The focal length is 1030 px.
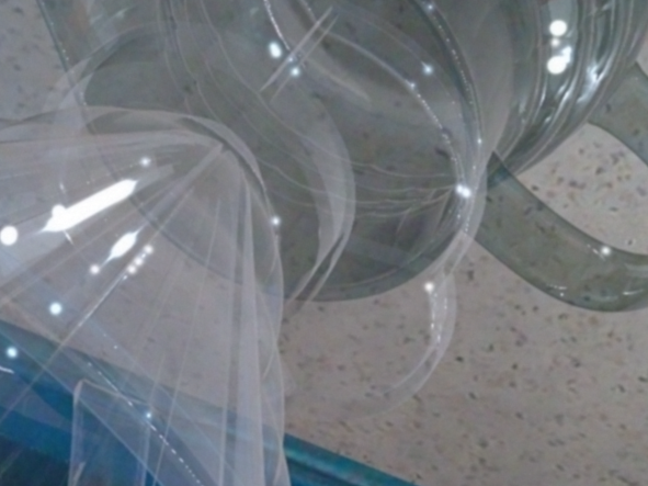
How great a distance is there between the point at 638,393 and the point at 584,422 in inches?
0.84

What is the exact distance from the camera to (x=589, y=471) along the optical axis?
1.068ft

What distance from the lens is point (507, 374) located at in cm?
31.6

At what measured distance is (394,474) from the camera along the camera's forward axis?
1.188 feet

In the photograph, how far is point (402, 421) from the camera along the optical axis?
345mm

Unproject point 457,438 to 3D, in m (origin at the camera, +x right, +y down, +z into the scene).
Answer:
(0.044, 0.064, 0.340)

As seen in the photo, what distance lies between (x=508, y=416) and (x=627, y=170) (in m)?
0.098

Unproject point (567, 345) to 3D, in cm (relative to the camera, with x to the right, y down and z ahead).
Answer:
(7.0, 3.0, 30.1)

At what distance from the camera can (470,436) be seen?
337 millimetres

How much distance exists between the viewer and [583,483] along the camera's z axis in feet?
1.081

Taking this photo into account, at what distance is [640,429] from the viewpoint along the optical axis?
0.308 metres

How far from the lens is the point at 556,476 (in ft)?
1.091

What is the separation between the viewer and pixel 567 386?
310 millimetres

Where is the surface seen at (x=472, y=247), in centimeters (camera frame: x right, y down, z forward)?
(4.2, 0.1, 29.4)
